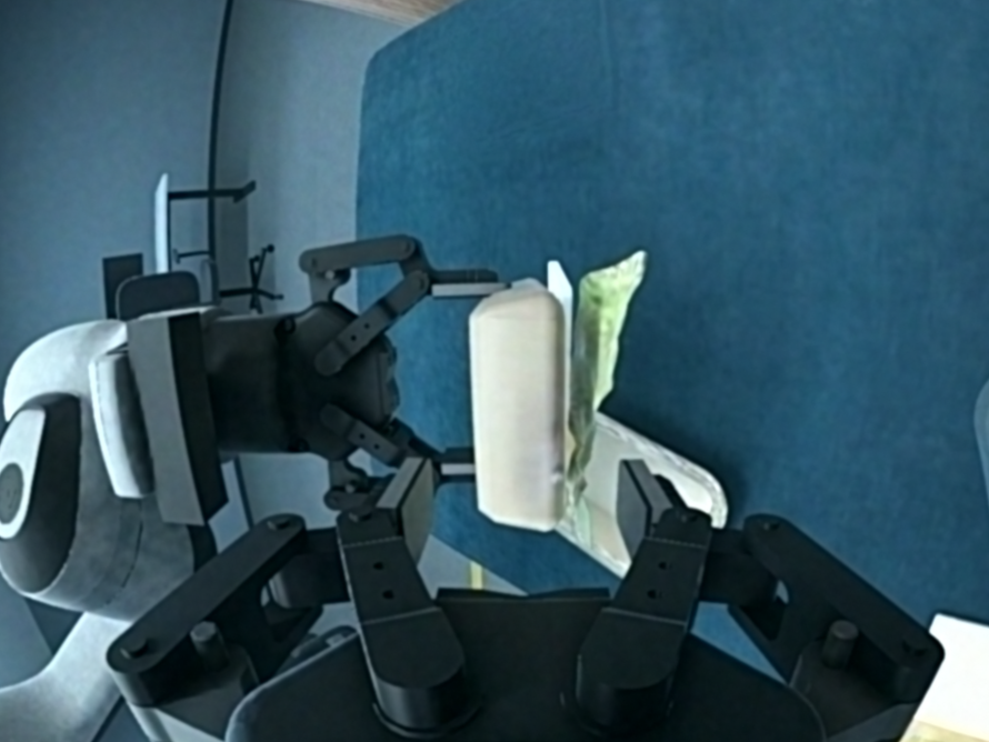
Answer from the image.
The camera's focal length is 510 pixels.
the spot at (558, 462) offset from fingertips along pointing direction (millimetres): 33
lateral move to align with the spot at (558, 462) (millimetres; count right as positive): 12
distance, fingertips to the spot at (282, 388) (millimetres): 149
the spot at (527, 431) along-axis distance ahead of gripper (millimetres): 31
TCP aim correction toward the spot at (527, 431) (millimetres; positive means right and down): 1, -9
